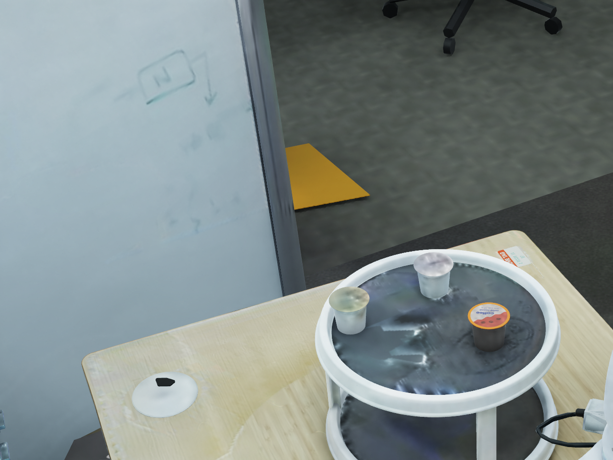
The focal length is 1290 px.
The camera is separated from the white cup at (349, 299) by 5 ft.
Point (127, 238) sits 8 ft from the camera.
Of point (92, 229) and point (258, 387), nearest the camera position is point (258, 387).
